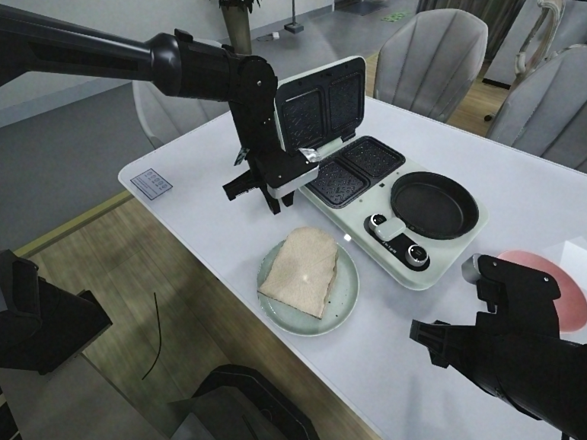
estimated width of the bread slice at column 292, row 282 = 10 centimetres
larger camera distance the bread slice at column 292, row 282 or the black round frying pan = The black round frying pan
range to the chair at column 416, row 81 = 126 centimetres
